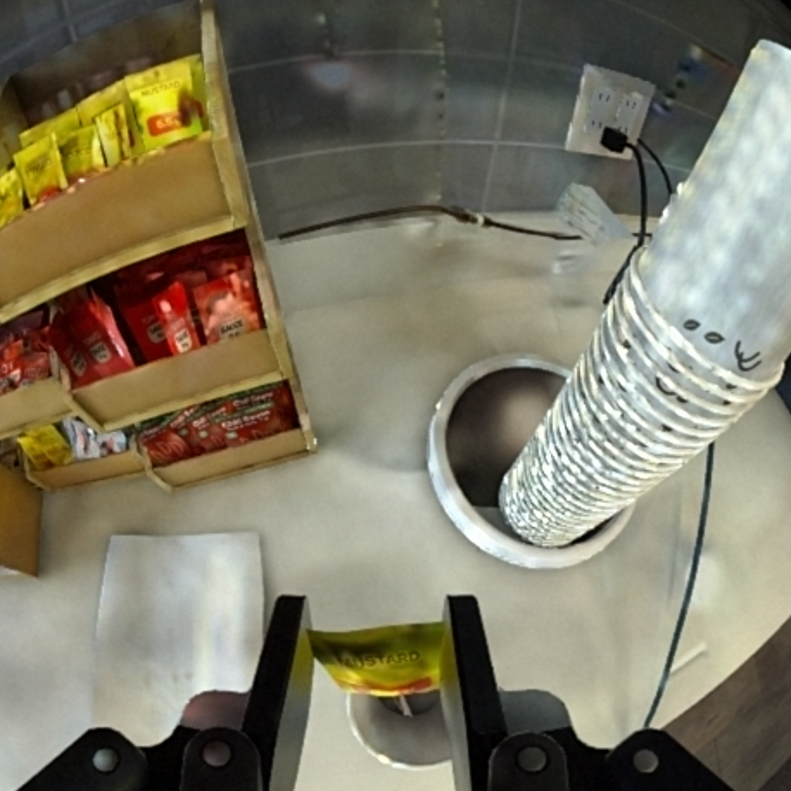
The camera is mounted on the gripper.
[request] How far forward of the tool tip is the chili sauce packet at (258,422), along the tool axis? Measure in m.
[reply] 0.261 metres
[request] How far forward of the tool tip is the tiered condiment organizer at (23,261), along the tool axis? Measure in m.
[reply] 0.085 metres
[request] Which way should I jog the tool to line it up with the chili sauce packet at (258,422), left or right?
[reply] Left
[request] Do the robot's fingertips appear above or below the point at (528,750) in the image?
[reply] Above
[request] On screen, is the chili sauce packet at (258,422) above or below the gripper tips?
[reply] Above
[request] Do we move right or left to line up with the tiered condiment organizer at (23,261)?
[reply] Left
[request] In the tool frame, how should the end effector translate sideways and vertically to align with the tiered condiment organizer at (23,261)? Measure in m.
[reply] Left by 0.179 metres / up by 0.109 metres
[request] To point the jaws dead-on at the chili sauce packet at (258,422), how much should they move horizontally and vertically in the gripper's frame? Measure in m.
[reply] Left by 0.108 metres / down by 0.036 metres
